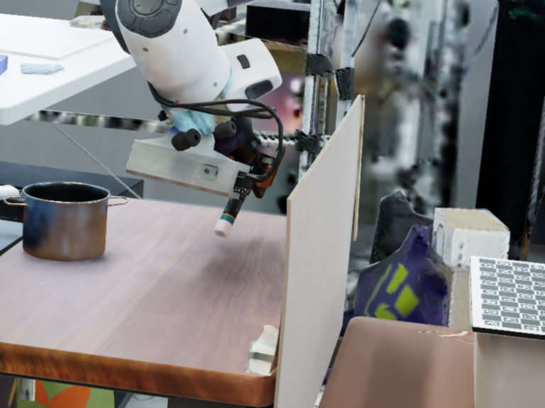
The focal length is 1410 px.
Q: What depth would a depth sensor at the camera report for the cardboard board seen at (295, 345)? Reply in plain English.
A: Estimated at 1.31 m.
Q: depth check: the spot at (127, 346) beyond the spot at (206, 235)? Answer yes or no.
A: no
Q: Give the depth of the spot at (162, 89) relative to the camera. Reply in plain English.
A: It's 1.48 m away.
Q: For this image, determine the depth of the silver pot seen at (59, 206). Reply in plain English.
A: That's 1.52 m.
Q: Compute the depth of the spot at (254, 178) in camera coordinates. Reply in plain English.
A: That's 1.49 m.
Q: Is the gap between the camera and the spot at (269, 315) smaller than 0.7 m? Answer yes or no.
A: no
Q: Say how far the cardboard board seen at (295, 345) is from the silver pot seen at (59, 206). Reply in plain English.
A: Just about 0.35 m.
